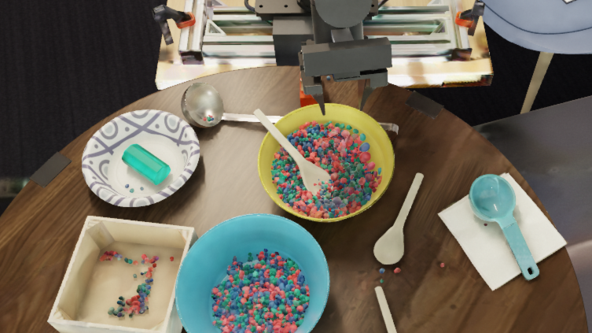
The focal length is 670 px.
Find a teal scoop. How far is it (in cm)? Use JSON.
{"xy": [497, 197], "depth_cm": 90.5}
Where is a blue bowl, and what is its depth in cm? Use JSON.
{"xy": [216, 247], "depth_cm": 81.9}
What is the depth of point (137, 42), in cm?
238.9
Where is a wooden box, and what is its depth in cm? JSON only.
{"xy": [79, 310], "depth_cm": 80.9}
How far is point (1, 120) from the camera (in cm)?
218.0
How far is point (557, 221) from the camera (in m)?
1.645
